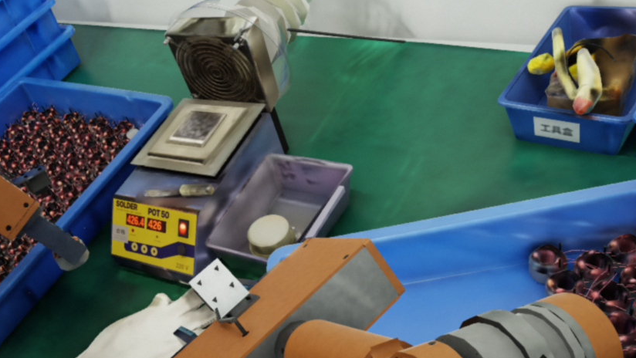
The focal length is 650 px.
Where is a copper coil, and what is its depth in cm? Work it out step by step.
Position in the image: (553, 260)
Endpoints: (529, 273), (563, 251)
Apparent span = √((563 - 529)² + (273 - 251)²) = 40 px
True span ≈ 3.9 cm
Distance = focal length × true span / apparent span = 650 × 3.9 / 40 = 63.4 cm
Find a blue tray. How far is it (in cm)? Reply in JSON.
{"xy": [60, 49], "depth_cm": 126.6}
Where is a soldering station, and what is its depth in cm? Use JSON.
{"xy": [144, 228], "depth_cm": 81.4}
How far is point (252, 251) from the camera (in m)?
0.788
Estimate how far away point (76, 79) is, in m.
1.282
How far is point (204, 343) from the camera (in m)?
0.436
